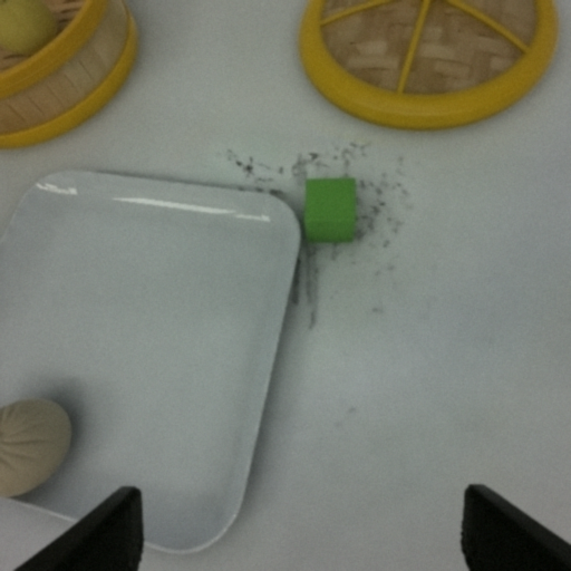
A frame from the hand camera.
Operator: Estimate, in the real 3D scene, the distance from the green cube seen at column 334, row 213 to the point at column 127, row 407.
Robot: Around 7.3 inches.
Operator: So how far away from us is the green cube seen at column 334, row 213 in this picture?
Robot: Around 9.2 inches.
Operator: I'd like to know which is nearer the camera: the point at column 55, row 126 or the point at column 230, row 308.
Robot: The point at column 230, row 308.
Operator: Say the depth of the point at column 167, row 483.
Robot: Around 8.6 inches.
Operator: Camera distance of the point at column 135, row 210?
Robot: Around 11.3 inches.
